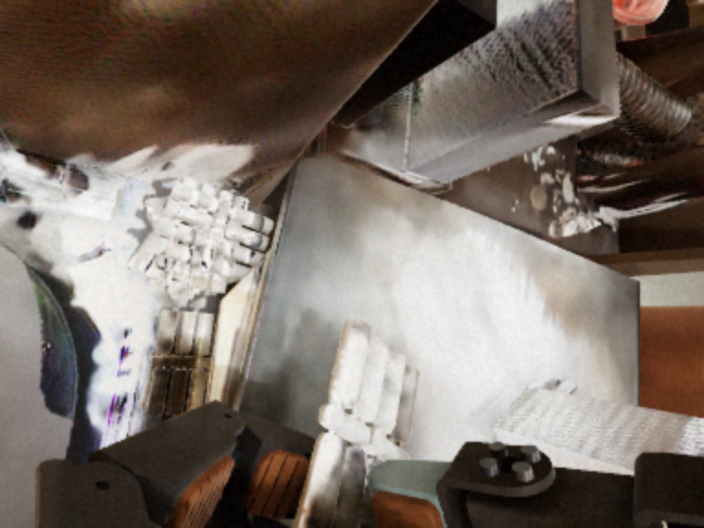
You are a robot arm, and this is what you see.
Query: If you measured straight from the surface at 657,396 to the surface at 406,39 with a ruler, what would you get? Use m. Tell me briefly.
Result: It comes to 0.448 m.
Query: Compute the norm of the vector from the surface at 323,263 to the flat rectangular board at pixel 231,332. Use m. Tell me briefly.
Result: Approximately 0.056 m.
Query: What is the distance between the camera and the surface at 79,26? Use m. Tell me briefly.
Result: Its depth is about 0.116 m.
